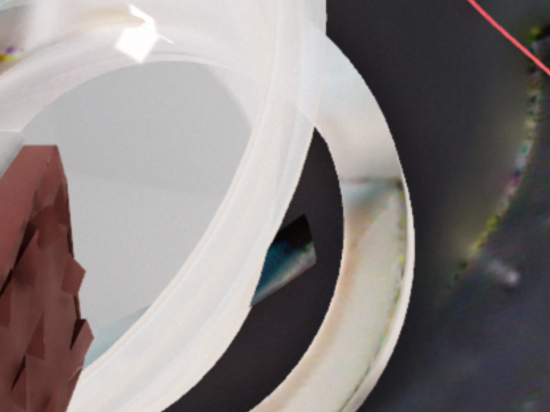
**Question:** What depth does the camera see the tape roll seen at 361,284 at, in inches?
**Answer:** 7in or so.

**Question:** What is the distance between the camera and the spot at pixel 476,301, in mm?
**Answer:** Looks like 200mm.

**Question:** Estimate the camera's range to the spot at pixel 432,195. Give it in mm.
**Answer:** About 205mm from the camera.

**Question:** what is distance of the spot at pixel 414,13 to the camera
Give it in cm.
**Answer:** 21cm or so.

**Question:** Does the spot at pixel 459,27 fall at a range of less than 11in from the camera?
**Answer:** yes

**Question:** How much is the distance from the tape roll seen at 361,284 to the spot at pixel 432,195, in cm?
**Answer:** They're about 3cm apart.

